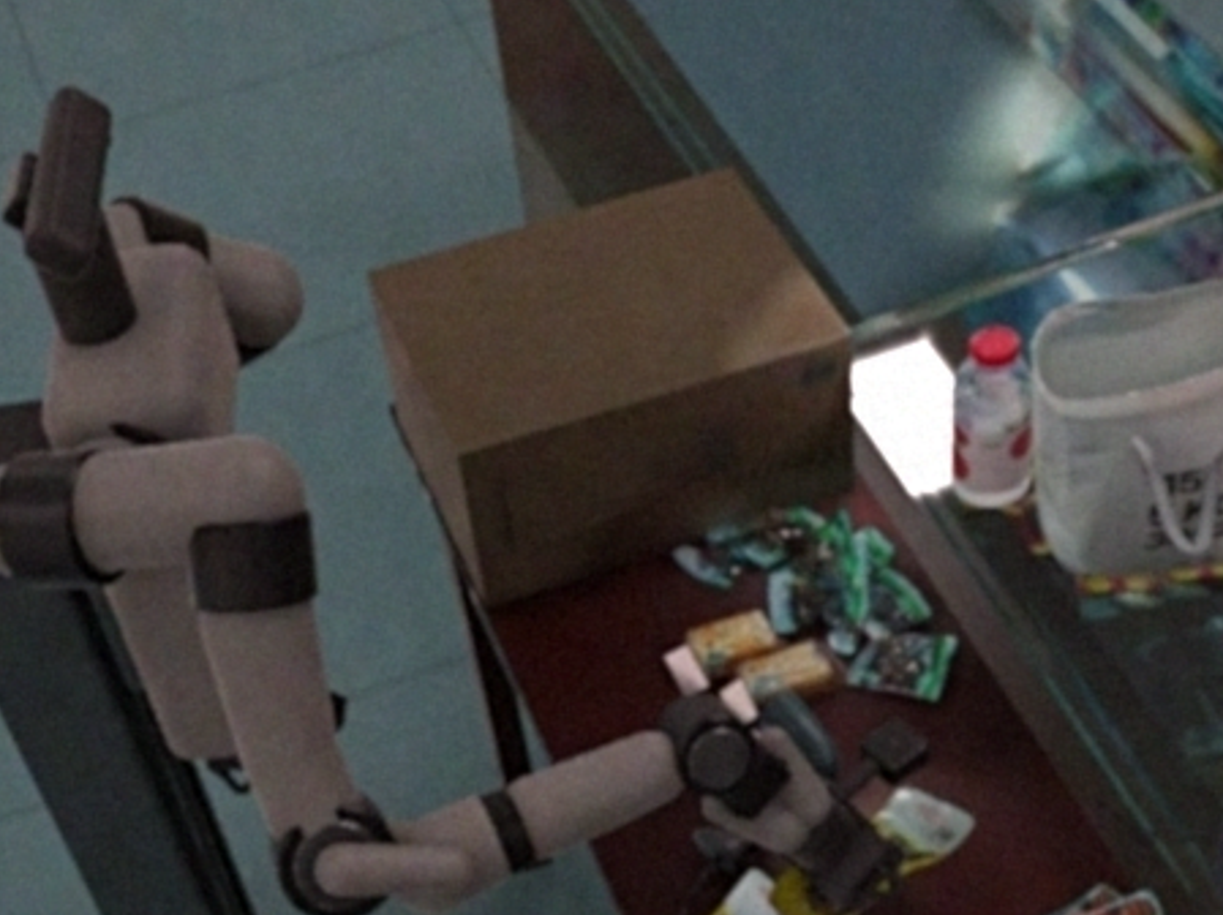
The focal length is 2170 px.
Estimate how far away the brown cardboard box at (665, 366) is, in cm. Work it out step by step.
Actual size ≈ 45.7 cm
Endpoints: (408, 444), (838, 315)
Apparent size = √((838 - 408)² + (444 - 315)²) = 449 px
Distance = focal length · actual size / apparent size = 2170 · 45.7 / 449 = 220.9 cm
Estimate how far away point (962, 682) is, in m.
2.02
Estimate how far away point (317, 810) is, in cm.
151.9
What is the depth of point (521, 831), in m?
1.56
